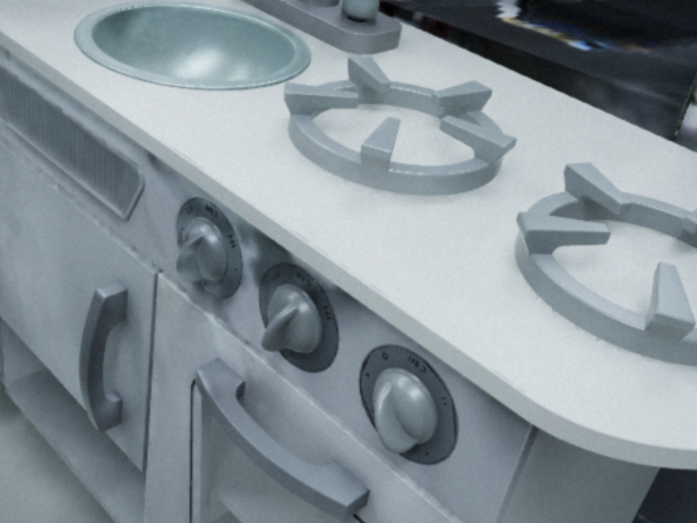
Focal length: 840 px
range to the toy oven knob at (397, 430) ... 384 mm
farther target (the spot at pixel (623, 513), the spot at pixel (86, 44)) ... the spot at pixel (623, 513)
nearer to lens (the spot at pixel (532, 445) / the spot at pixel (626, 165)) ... the spot at pixel (532, 445)
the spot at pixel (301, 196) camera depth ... 438 mm
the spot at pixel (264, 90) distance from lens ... 545 mm
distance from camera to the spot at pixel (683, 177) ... 533 mm
